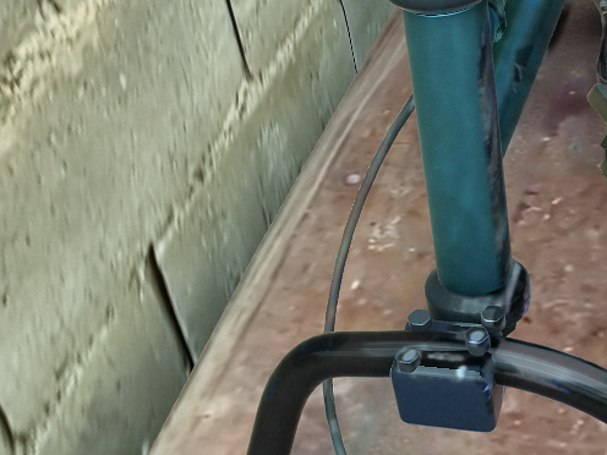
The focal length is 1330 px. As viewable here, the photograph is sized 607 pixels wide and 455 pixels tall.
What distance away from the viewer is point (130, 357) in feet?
3.440

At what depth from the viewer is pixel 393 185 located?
3.513 feet

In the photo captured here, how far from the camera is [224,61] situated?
3.721 ft

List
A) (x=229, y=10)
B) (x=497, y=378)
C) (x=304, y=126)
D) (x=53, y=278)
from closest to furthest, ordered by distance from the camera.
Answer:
(x=497, y=378) → (x=53, y=278) → (x=229, y=10) → (x=304, y=126)

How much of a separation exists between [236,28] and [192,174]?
0.139 metres

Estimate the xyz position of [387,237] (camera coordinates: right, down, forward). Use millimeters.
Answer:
(64, 8, 1025)

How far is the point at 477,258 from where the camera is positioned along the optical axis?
0.602 meters

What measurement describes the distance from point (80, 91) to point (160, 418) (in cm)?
30.4

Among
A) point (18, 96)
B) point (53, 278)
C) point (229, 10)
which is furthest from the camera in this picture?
point (229, 10)

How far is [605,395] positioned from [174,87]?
565 mm

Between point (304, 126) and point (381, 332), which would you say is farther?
point (304, 126)

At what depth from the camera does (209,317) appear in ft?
3.797

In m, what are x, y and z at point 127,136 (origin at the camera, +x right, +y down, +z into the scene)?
(-0.132, -0.069, 1.006)

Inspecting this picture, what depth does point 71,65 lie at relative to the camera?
36.49 inches

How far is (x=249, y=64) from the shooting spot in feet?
3.883

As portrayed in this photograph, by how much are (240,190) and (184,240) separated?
0.343ft

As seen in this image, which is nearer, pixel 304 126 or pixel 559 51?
pixel 559 51

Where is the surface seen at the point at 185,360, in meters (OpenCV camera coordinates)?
(-0.101, 0.114, 1.137)

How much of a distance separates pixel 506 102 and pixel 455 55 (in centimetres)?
7.1

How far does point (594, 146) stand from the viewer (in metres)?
1.057

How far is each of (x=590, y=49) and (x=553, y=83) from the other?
0.178ft

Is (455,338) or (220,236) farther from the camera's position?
(220,236)

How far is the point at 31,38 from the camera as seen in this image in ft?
2.903
